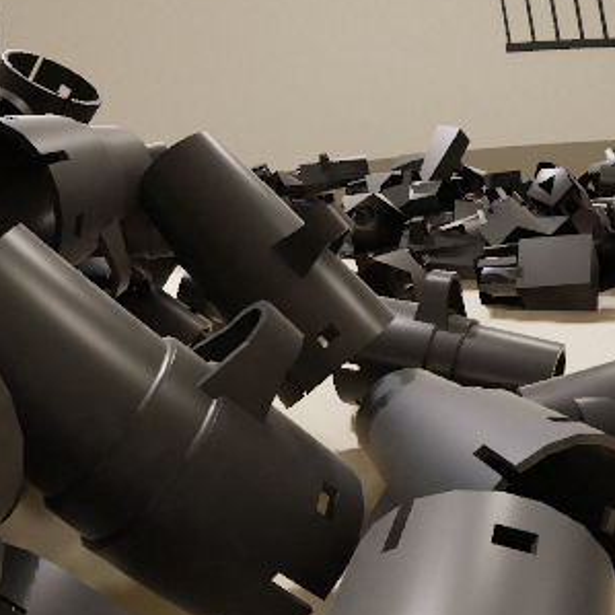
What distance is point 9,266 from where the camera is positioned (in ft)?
0.15

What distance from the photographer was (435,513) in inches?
1.69

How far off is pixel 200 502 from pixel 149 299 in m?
0.09

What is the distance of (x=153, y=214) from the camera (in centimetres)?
10.1

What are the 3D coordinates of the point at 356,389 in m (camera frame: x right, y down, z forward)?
(0.010, 0.017, 0.120)

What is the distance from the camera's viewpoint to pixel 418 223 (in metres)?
0.24

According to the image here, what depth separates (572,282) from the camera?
0.17 meters

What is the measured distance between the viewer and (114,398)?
47 mm

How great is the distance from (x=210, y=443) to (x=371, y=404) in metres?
0.04

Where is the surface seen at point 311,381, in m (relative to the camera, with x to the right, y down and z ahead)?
(0.001, 0.012, 0.093)

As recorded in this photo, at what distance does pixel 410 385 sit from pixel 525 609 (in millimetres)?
52

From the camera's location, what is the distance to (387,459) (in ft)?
0.24

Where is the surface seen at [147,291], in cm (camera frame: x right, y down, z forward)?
(-3.7, -0.4, 13.1)

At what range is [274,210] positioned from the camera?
99mm

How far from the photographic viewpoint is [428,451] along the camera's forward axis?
0.202 feet
